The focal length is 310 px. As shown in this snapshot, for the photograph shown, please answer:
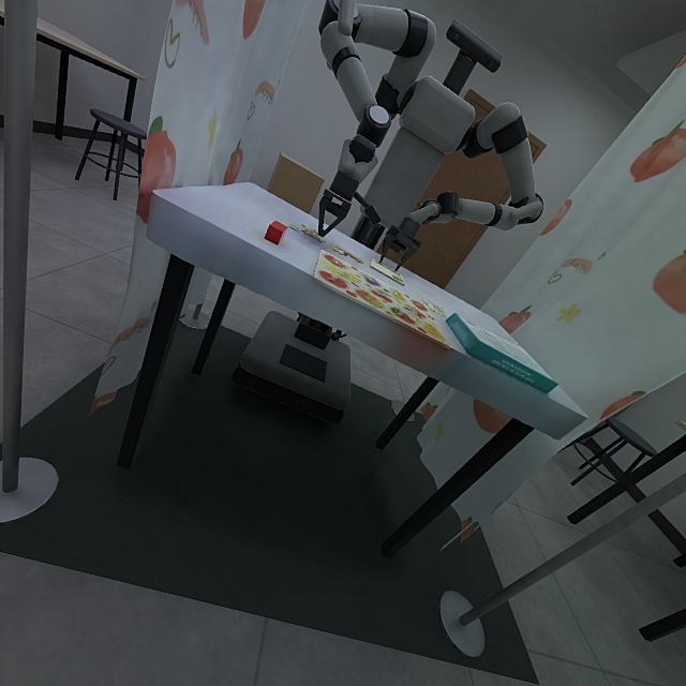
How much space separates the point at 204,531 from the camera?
819mm

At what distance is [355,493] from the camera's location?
115.3cm

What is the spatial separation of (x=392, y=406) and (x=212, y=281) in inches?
52.01

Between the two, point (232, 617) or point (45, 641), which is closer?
point (45, 641)

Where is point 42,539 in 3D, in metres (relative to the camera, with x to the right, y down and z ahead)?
(-0.635, 0.416, 0.661)

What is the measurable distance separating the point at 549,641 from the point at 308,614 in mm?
892

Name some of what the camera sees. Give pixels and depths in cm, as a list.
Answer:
- beige fruit puzzle board (323,263): 61.2 cm

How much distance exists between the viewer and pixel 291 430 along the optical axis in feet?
4.101

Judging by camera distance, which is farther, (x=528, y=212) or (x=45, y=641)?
(x=528, y=212)

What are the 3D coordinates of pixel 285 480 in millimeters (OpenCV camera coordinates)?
(-194, 465, 1056)

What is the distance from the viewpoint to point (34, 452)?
2.550 ft

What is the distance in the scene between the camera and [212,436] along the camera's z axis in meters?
1.055

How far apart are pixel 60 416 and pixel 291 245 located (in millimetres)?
832

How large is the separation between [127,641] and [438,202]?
124.9cm

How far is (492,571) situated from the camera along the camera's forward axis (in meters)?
1.170

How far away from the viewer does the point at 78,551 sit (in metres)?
0.674

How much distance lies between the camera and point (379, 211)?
1.076 meters

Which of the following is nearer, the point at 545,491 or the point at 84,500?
the point at 84,500
